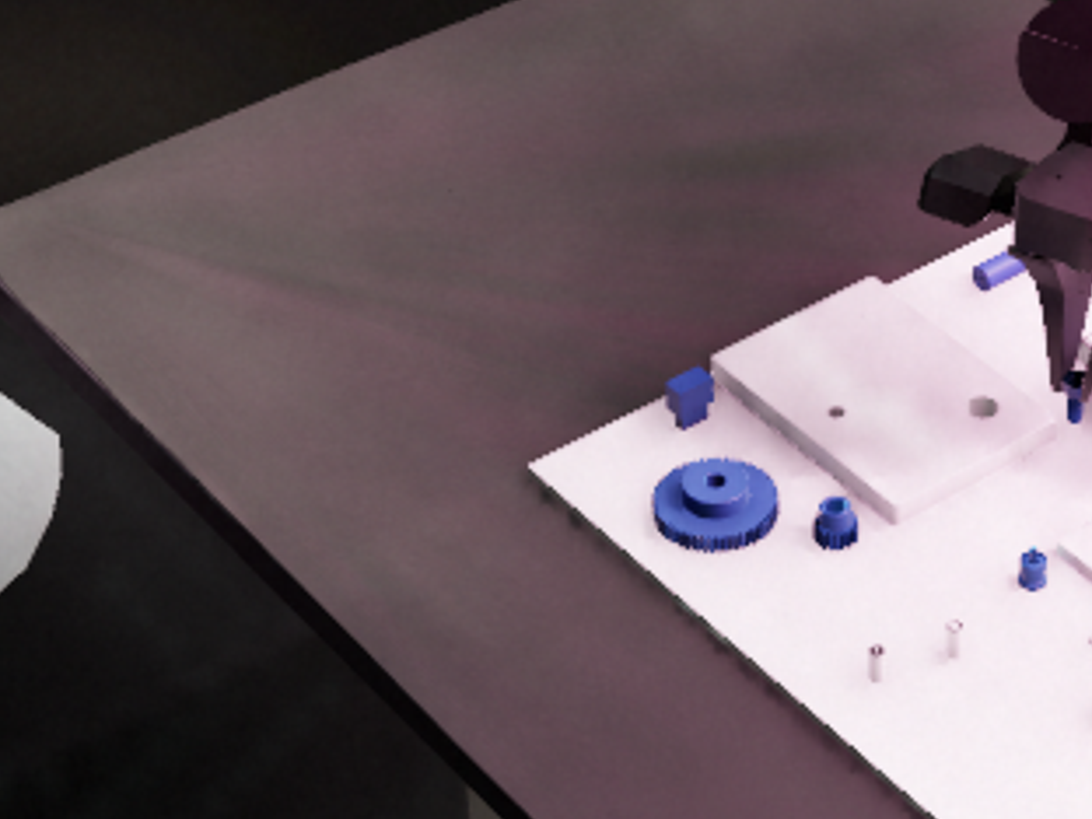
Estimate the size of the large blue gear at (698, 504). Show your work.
Physical span ≈ 6.2 cm
Edge pixels: (651, 504), (779, 504)
Span in the image = 779 − 651 = 128 px
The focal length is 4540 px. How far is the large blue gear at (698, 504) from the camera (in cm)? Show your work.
Distance = focal length × physical span ÷ span in the image = 4540 × 6.2 ÷ 128 = 219.9 cm
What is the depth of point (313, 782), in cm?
302.3
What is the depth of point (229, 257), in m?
2.39
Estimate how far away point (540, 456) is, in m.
2.27
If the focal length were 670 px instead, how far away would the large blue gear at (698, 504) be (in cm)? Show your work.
Distance = focal length × physical span ÷ span in the image = 670 × 6.2 ÷ 128 = 32.5 cm
